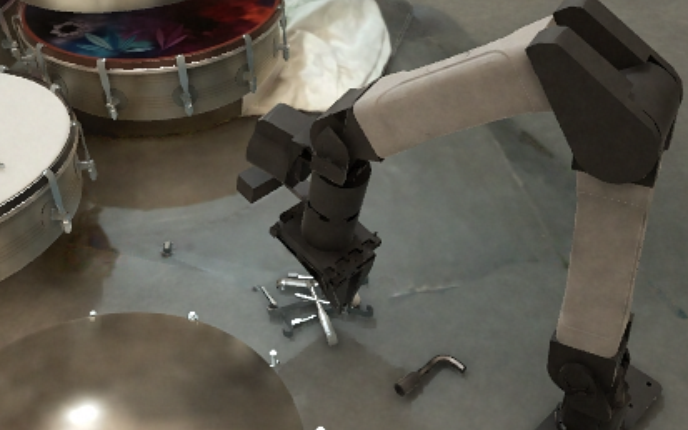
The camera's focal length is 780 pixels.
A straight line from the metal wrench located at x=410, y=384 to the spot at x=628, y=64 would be 423 mm long.
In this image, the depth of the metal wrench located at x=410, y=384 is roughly 840 mm.
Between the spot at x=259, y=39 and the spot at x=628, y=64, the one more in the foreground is the spot at x=628, y=64.
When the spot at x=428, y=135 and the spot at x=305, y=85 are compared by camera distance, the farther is the spot at x=305, y=85.
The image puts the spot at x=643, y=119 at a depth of 528 mm.
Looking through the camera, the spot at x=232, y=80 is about 1143 mm away.
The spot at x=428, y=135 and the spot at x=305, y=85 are 645 mm apart.
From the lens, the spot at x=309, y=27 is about 1346 mm away.
